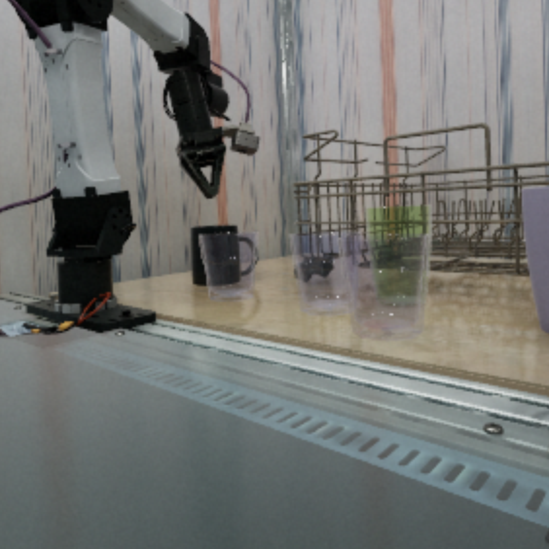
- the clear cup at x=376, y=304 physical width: 2.7 inches
